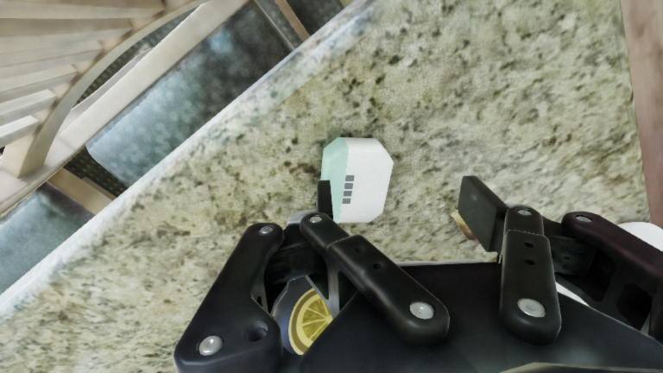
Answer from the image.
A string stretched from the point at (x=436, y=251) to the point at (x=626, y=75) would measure 186 millimeters.
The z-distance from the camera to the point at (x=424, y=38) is 188 millimeters.
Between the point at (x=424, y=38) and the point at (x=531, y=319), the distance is 166 millimeters.
